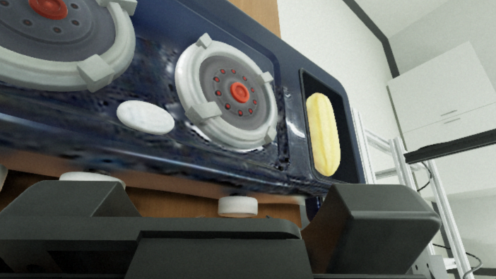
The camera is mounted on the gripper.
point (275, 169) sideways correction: Right: 3 centimetres.
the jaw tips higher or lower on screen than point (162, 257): Higher.
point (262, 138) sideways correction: Right: 2 centimetres.
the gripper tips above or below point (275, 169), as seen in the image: Below.
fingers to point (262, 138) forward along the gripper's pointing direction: 3 centimetres.
